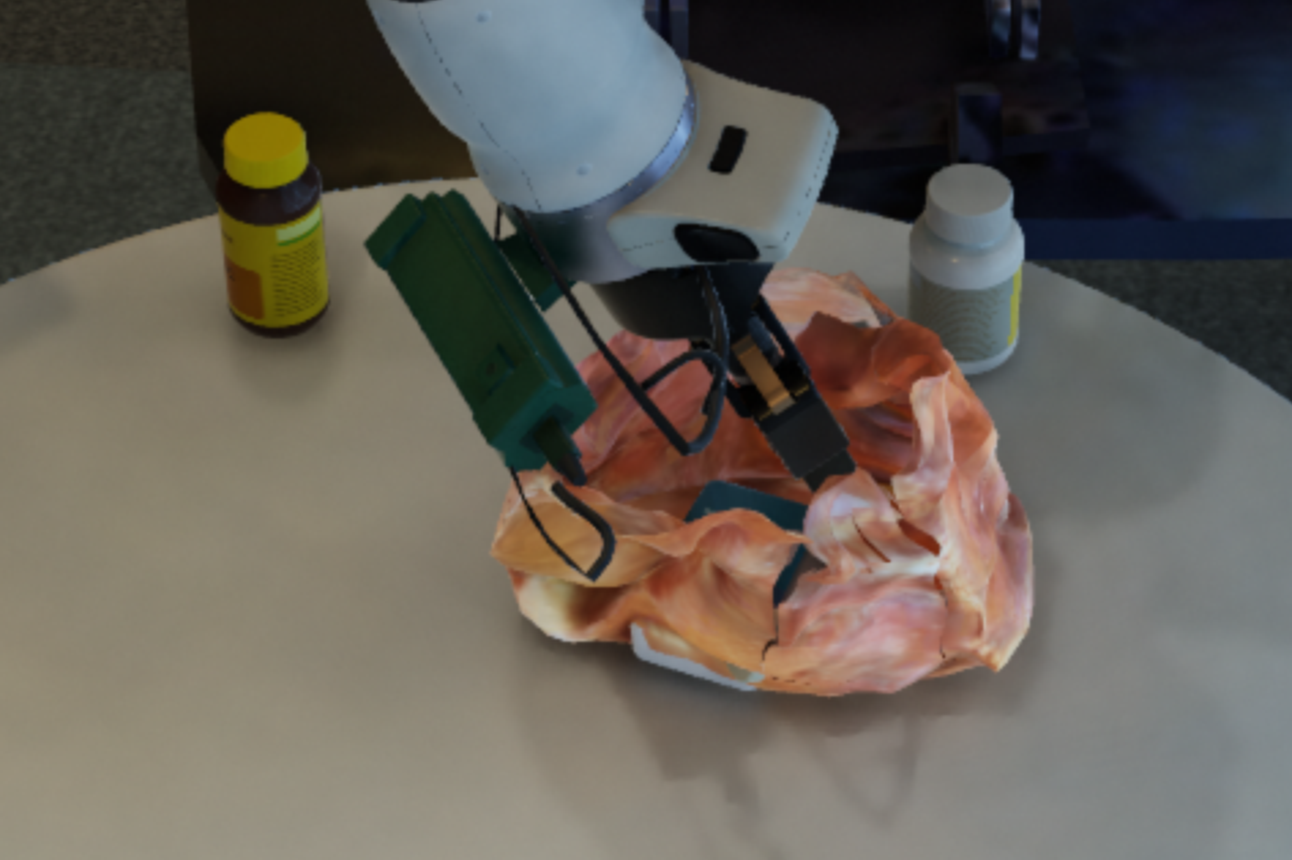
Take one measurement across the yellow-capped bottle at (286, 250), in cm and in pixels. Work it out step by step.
Physical size ≈ 4.8 cm
Endpoints: (224, 256), (324, 247)
Size in pixels = √((324 - 224)² + (256 - 247)²) = 100 px
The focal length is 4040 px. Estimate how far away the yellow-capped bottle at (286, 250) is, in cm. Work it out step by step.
Depth = focal length · physical size / size in pixels = 4040 · 4.8 / 100 = 193.9 cm
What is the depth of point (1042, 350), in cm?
195.5
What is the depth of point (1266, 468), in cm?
189.6
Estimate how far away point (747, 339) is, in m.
1.597
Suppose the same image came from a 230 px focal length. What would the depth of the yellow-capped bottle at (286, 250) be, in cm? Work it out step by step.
Depth = focal length · physical size / size in pixels = 230 · 4.8 / 100 = 11.0 cm
